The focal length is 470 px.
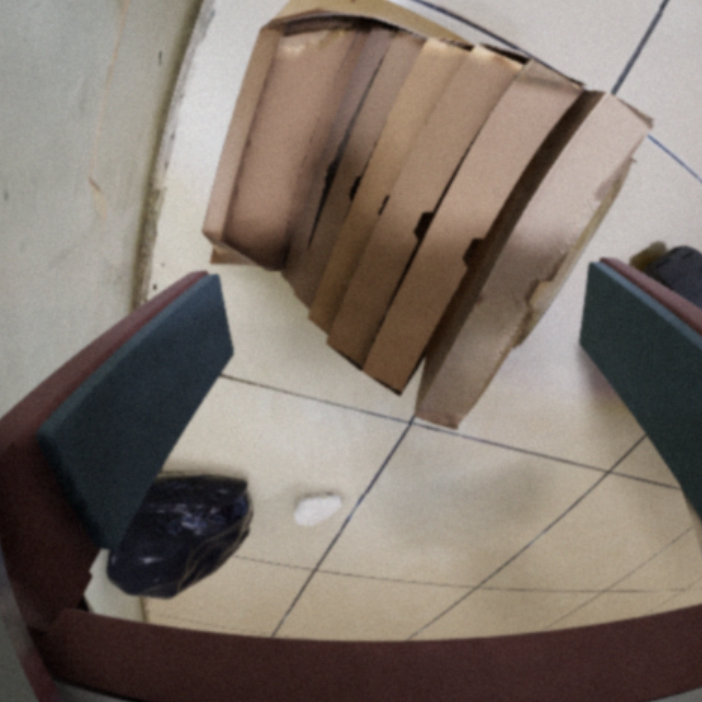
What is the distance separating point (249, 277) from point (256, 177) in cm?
16.2

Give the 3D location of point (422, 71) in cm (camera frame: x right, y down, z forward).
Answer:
(3.1, -13.7, 19.7)

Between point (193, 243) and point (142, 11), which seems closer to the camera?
point (142, 11)

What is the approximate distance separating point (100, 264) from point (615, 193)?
371 mm

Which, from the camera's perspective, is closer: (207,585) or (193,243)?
(193,243)

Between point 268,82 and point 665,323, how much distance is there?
0.817 feet

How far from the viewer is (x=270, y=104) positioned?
245mm

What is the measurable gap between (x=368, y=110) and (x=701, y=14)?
0.34 m

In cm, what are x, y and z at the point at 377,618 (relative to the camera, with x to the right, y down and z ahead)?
(5.1, 60.2, 93.1)

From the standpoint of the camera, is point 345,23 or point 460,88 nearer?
point 460,88

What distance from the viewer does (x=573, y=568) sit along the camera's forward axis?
824 millimetres

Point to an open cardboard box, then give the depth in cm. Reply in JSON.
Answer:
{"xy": [493, 148], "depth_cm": 17.9}

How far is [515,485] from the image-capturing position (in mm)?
629

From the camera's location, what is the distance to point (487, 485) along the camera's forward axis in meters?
0.63

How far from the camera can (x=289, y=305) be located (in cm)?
44.6

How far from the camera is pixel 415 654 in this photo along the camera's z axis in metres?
0.02

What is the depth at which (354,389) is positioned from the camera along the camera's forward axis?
0.51 m

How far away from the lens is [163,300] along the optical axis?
8.0 cm
